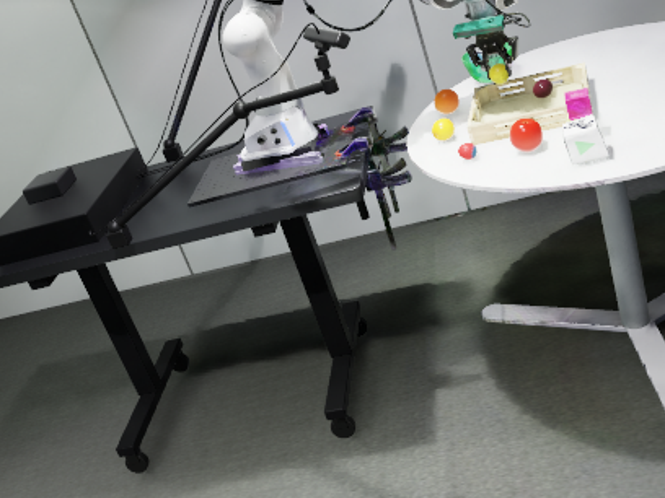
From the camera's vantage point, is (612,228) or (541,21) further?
(541,21)

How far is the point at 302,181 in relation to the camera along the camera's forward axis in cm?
232.9

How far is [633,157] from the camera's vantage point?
1950 mm

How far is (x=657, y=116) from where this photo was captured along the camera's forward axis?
6.849 ft

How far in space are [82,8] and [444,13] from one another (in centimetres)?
136.8

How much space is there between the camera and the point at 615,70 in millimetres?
2412

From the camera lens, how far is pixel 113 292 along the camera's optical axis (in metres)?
2.764

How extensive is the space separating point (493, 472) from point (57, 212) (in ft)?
4.481

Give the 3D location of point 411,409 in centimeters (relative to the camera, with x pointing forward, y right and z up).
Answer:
(264.4, 23.2, -47.2)

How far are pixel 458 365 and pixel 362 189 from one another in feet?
2.642

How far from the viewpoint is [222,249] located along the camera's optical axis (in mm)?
3792

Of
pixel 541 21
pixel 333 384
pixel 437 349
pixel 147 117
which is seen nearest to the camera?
pixel 333 384

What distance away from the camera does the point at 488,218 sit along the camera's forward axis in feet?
11.528

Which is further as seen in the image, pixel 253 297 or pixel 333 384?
pixel 253 297

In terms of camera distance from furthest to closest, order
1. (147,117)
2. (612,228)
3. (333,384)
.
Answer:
1. (147,117)
2. (333,384)
3. (612,228)

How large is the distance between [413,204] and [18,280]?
1.698 metres

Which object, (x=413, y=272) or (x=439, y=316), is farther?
(x=413, y=272)

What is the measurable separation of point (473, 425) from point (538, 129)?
2.872 feet

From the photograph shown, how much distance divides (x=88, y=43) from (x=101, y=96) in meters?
0.221

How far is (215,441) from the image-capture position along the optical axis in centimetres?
279.6

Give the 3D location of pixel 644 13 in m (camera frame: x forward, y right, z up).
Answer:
(3.146, 1.100, 0.832)

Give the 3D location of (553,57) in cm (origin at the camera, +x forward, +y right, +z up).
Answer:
(265.4, 65.8, 57.2)

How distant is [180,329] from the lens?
3505 mm
